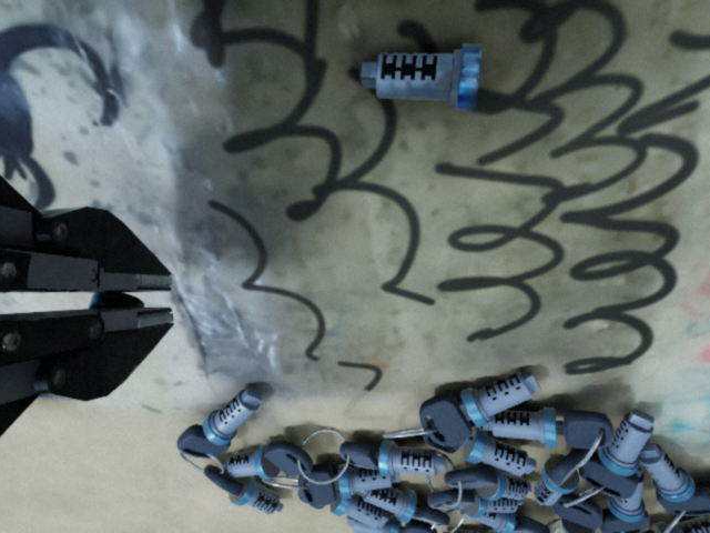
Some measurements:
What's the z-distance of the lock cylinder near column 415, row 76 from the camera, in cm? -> Roughly 12.7 centimetres.
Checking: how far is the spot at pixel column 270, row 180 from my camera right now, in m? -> Roughly 0.164 metres.
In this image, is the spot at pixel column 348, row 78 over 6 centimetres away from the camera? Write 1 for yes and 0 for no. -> 1
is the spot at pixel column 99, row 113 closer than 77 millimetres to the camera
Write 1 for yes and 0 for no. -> 0
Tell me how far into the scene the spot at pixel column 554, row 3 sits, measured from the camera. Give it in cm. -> Roughly 12.7 centimetres.
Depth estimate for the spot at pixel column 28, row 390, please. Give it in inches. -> Roughly 4.1 inches.
